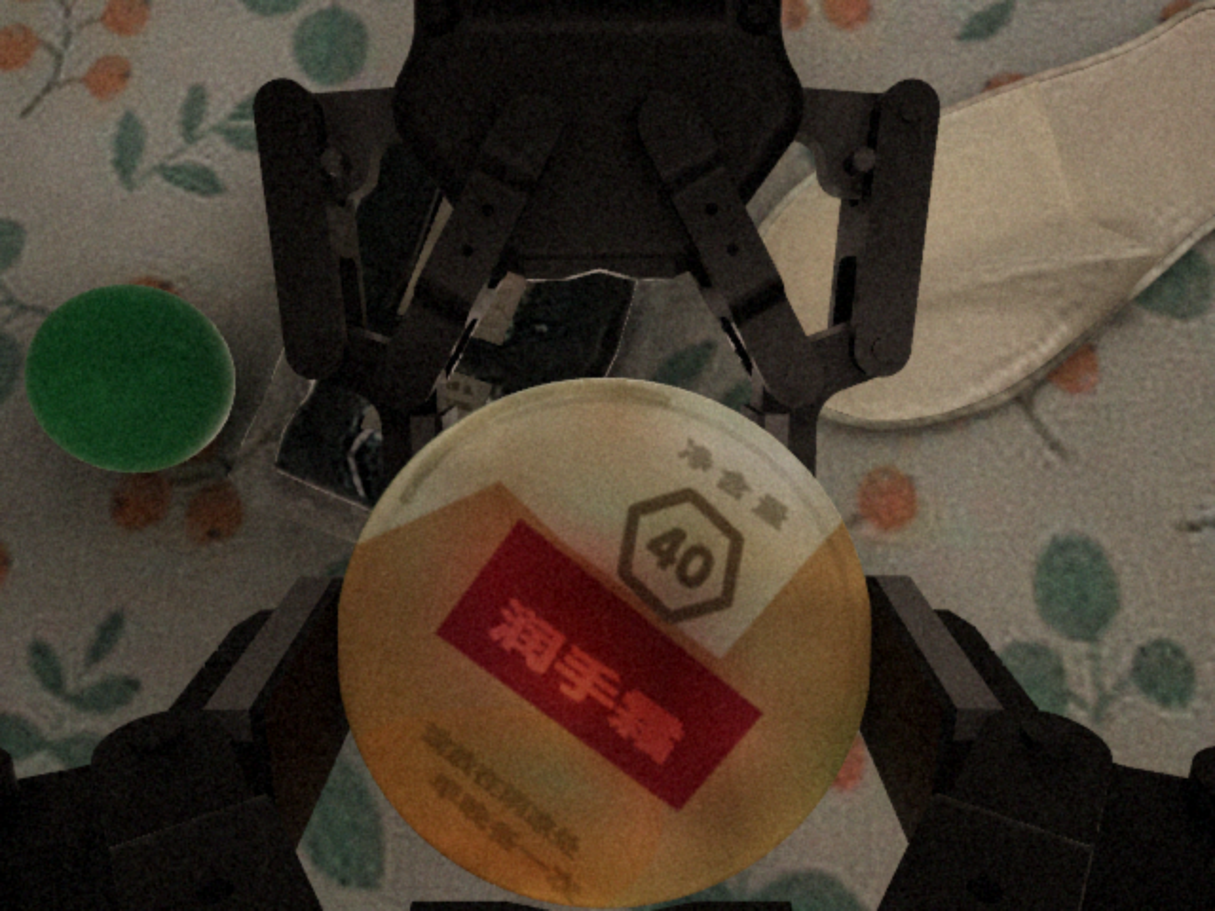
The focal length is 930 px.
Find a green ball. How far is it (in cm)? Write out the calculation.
Location: (171, 376)
Opposite edges: (130, 284), (130, 472)
Span in pixels = 472 - 284 = 188 px
True span ~ 6.0 cm
Distance from the camera = focal length * true span / span in pixels = 930 * 6.0 / 188 = 29.7 cm
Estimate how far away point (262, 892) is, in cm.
6.8
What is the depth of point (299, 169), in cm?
18.6
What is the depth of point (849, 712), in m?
0.129
